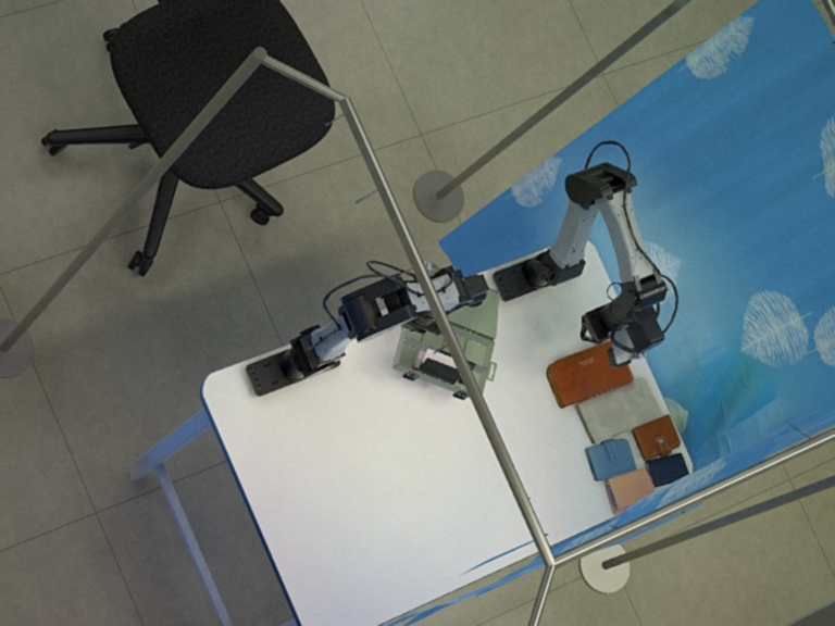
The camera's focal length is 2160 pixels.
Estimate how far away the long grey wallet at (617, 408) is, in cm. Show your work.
True span ≈ 9.7 cm
Edge pixels: (610, 390), (627, 431)
Span in pixels = √((627 - 610)² + (431 - 390)²) = 44 px
Distance = focal length · true span / span in pixels = 2160 · 9.7 / 44 = 476.2 cm
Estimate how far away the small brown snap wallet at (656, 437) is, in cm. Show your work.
True span ≈ 8.1 cm
Edge pixels: (650, 421), (664, 456)
Span in pixels = √((664 - 650)² + (456 - 421)²) = 38 px
Distance = focal length · true span / span in pixels = 2160 · 8.1 / 38 = 460.4 cm
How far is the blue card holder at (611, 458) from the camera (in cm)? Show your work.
True span ≈ 8.1 cm
Edge pixels: (604, 440), (615, 475)
Span in pixels = √((615 - 604)² + (475 - 440)²) = 37 px
Distance = focal length · true span / span in pixels = 2160 · 8.1 / 37 = 472.9 cm
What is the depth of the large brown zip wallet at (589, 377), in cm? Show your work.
True span ≈ 10.2 cm
Edge pixels: (579, 351), (596, 394)
Span in pixels = √((596 - 579)² + (394 - 351)²) = 46 px
Distance = focal length · true span / span in pixels = 2160 · 10.2 / 46 = 479.0 cm
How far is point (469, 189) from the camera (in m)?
5.598
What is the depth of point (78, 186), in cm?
516.7
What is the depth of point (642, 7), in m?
5.985
